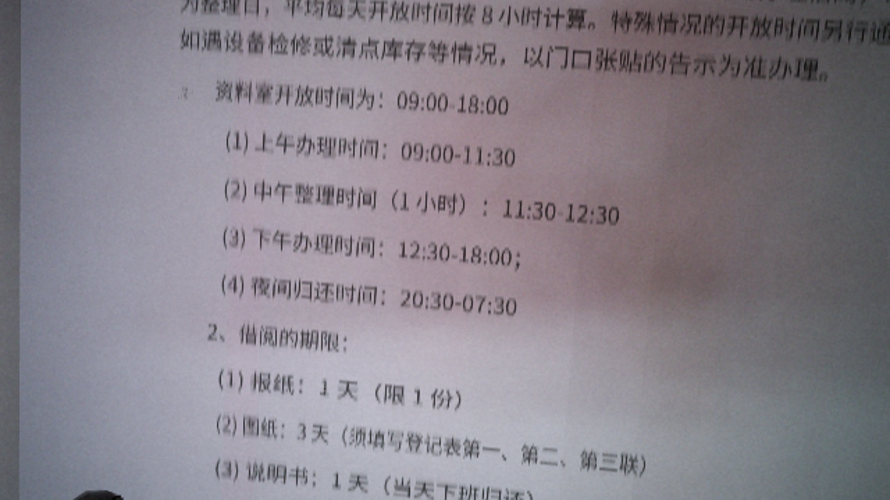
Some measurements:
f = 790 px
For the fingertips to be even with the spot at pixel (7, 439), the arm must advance 2 inches.
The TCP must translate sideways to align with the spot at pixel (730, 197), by 2 inches right.
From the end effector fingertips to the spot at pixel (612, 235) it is 3 inches.
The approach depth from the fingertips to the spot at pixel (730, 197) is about 3 inches.
